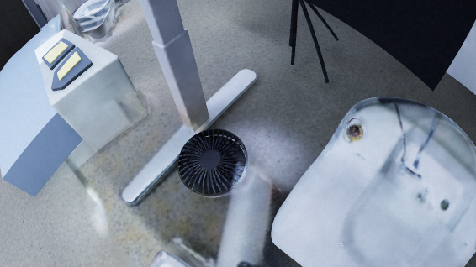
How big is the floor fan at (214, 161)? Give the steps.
True size ≈ 20.5 cm
Endpoints: (188, 188), (238, 137)
Size in pixels = √((238 - 188)² + (188 - 137)²) = 71 px
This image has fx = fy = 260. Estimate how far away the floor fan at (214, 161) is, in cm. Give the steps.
Depth = focal length × true size / size in pixels = 260 × 20.5 / 71 = 75.1 cm
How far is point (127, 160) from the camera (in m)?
0.866
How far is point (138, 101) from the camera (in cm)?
85.5
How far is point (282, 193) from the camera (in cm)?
73.2
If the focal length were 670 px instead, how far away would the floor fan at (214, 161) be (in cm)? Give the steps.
Depth = focal length × true size / size in pixels = 670 × 20.5 / 71 = 193.5 cm
